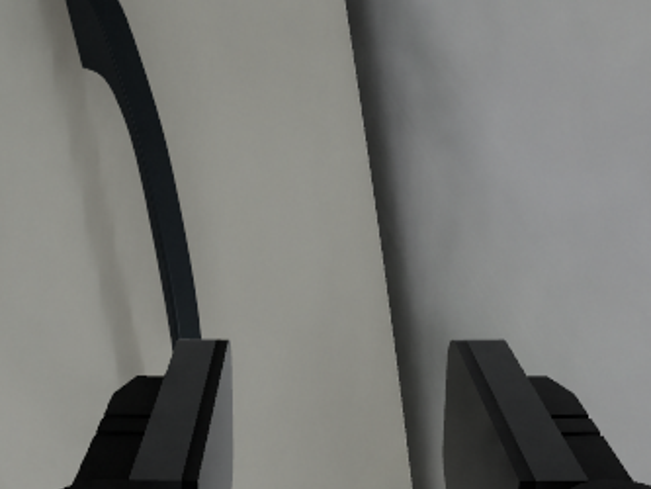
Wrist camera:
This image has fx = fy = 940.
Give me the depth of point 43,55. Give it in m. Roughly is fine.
Around 0.21 m.

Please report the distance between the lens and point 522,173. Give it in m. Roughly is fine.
It's 0.25 m away.

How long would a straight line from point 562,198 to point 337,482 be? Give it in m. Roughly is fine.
My estimate is 0.11 m.

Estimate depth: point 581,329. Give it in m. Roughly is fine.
It's roughly 0.25 m from the lens.

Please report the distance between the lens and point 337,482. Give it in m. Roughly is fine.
Around 0.28 m.

